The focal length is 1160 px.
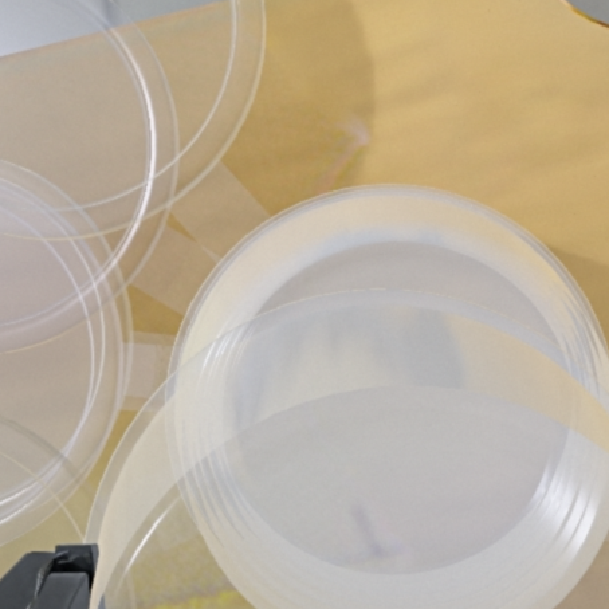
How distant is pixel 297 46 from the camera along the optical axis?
16.3cm

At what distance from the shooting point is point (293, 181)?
164 millimetres

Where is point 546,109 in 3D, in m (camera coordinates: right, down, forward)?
(0.034, -0.027, 0.159)

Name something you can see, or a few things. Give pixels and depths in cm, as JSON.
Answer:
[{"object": "empty cup", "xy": [393, 483], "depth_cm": 6.9}]

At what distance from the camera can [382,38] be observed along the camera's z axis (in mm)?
162

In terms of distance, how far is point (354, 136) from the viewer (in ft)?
0.533

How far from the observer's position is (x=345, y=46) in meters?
0.162

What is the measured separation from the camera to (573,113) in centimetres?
15.9

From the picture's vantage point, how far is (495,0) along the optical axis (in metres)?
0.160

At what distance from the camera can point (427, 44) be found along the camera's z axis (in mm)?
161
